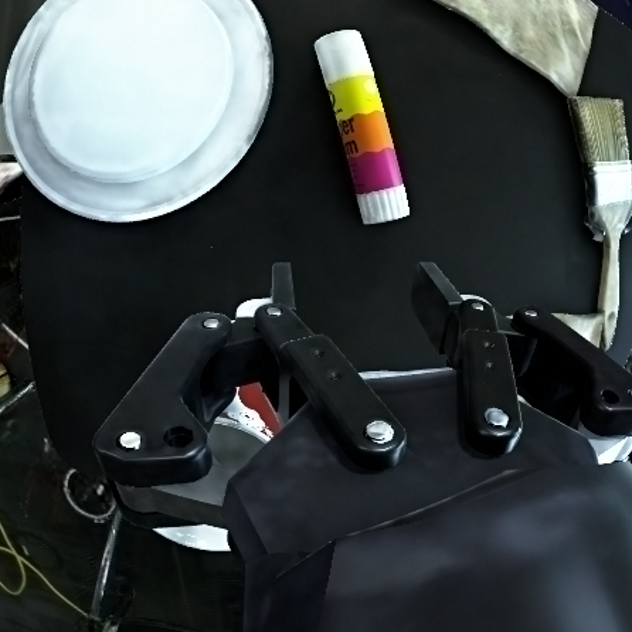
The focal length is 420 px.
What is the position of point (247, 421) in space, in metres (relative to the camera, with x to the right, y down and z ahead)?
(-0.033, 0.053, 0.200)

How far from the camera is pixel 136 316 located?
263 millimetres

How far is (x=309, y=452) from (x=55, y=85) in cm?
26.7

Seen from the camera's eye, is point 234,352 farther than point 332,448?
Yes

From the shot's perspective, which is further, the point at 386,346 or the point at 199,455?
the point at 386,346

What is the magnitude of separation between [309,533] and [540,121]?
311 millimetres

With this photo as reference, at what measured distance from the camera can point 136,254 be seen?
25.1cm

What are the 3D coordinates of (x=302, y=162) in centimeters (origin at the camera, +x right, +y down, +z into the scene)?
(-0.7, -9.6, 24.7)

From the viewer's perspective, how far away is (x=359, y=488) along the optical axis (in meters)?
0.073

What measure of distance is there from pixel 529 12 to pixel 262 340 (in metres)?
0.307

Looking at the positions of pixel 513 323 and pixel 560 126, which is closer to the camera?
pixel 513 323

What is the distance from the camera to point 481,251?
0.278 meters

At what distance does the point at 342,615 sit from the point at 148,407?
0.062m

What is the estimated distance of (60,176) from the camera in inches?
8.89

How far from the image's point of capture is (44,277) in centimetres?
24.7

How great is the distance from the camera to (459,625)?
0.102 ft

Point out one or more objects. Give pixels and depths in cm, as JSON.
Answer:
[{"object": "glue stick", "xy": [380, 207], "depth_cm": 23.3}, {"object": "white plate", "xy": [193, 80], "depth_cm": 21.2}, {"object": "paint brush", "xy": [604, 167], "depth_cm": 25.5}]

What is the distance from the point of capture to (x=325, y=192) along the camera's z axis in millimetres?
254
